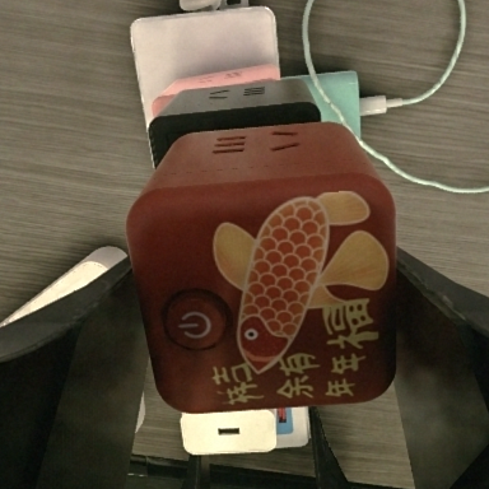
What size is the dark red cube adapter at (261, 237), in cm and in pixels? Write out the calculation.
True span ≈ 7.2 cm
Edge pixels: (254, 127), (273, 408)
Span in the image = √((273 − 254)² + (408 − 127)²) = 282 px
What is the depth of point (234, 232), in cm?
10.7
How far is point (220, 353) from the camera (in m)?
0.117
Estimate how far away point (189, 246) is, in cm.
10.8
